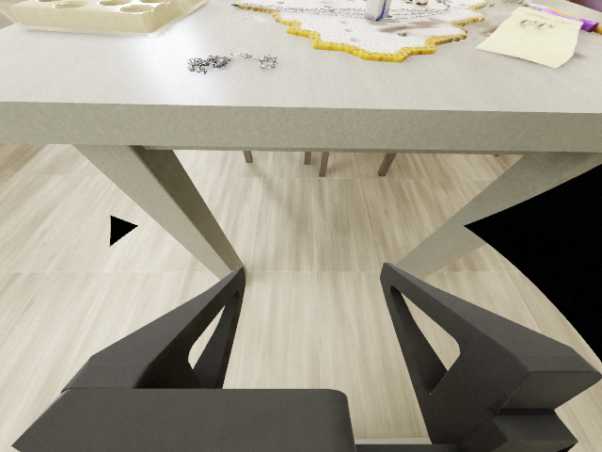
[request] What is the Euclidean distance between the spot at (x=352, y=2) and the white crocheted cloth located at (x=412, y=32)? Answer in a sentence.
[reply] Measured in 3D, the distance from the spot at (x=352, y=2) to the white crocheted cloth located at (x=412, y=32) is 17.3 cm.
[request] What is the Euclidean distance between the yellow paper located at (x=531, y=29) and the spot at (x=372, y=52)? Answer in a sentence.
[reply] Measured in 3D, the distance from the yellow paper located at (x=531, y=29) to the spot at (x=372, y=52) is 27.5 cm.
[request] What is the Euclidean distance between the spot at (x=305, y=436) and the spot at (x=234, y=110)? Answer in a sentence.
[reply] Measured in 3D, the distance from the spot at (x=305, y=436) to the spot at (x=234, y=110) is 20.2 cm.
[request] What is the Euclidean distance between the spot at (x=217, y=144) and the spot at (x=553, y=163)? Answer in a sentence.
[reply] Measured in 3D, the distance from the spot at (x=217, y=144) to the spot at (x=553, y=163) is 54.4 cm.
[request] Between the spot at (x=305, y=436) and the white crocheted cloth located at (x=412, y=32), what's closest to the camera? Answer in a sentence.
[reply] When the spot at (x=305, y=436) and the white crocheted cloth located at (x=412, y=32) are compared by distance to the camera, the closer is the spot at (x=305, y=436).
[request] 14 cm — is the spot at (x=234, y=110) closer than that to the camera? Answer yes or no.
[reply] no
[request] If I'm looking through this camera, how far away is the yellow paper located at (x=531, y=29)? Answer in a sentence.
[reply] The range from the camera to the yellow paper located at (x=531, y=29) is 28.8 cm.
